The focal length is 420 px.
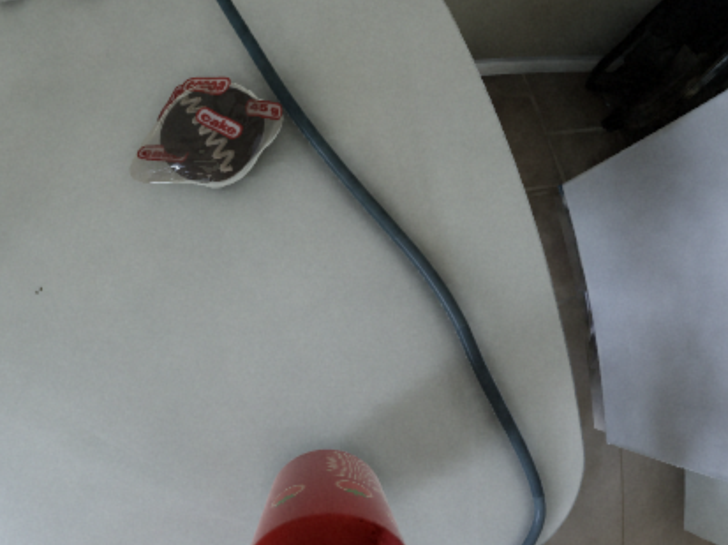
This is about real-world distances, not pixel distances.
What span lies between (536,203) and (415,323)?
100.4 cm

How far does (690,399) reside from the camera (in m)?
0.68

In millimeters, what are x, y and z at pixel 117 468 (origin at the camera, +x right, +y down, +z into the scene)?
(-158, 130, 222)

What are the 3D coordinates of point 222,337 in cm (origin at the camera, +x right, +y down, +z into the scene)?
(-8.5, 4.0, 24.4)

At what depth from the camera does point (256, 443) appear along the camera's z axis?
0.24 m

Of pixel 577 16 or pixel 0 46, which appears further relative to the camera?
pixel 577 16

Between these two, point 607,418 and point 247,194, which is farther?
point 607,418

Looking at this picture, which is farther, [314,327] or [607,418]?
[607,418]

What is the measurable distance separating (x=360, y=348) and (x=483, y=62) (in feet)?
3.61

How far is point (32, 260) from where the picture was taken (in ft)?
0.75

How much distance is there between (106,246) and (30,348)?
9.3cm

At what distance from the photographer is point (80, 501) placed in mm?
213

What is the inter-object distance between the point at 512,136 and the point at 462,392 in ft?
3.48

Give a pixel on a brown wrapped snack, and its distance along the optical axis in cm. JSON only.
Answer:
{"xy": [196, 143], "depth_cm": 21.8}

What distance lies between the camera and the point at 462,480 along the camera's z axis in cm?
25.7

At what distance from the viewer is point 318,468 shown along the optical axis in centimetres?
18.7

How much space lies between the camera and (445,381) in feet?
0.86

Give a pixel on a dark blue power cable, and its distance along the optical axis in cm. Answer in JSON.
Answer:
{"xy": [476, 364], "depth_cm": 24.7}

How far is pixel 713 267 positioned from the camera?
602 mm
